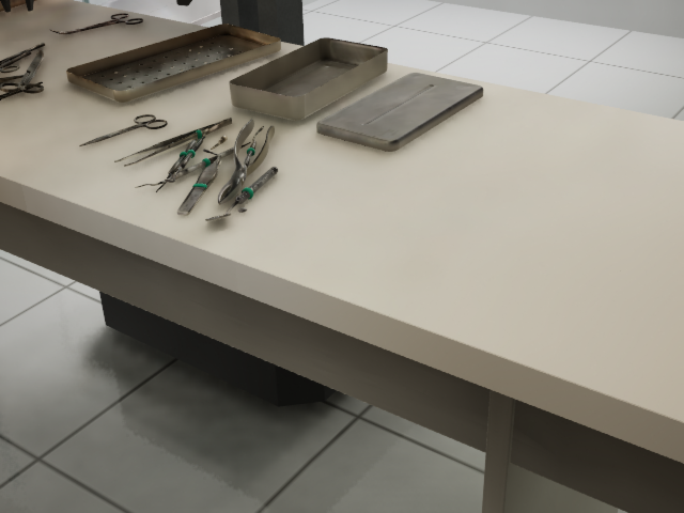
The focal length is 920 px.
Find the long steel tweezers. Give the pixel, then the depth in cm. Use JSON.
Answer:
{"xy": [158, 146], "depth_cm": 96.7}

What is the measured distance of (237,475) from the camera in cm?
163.1

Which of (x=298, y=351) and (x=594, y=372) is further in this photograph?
(x=298, y=351)

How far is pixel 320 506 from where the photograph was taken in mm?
1562

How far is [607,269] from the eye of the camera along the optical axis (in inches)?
29.15

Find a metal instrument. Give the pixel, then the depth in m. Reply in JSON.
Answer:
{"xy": [245, 196], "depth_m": 0.857}

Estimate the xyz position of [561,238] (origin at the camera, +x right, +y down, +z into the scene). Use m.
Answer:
(0.188, -0.015, 0.786)

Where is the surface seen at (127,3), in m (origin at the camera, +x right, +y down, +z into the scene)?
(-0.709, -0.836, 3.039)

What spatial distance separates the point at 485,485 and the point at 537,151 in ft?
1.184

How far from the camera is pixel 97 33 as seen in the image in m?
1.345

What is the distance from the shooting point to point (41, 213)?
0.911m

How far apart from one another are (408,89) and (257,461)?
845 millimetres

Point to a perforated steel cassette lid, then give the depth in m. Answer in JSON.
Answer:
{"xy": [258, 49], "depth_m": 1.213}

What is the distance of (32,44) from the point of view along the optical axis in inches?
51.51

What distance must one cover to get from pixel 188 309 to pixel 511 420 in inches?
13.63

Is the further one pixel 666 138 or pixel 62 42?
pixel 62 42

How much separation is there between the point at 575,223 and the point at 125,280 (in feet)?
1.474

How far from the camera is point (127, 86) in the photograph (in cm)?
114.2

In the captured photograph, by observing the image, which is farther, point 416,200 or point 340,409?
point 340,409

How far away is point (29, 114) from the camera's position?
107.0cm

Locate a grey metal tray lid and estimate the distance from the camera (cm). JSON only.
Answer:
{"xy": [373, 128], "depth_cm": 97.7}
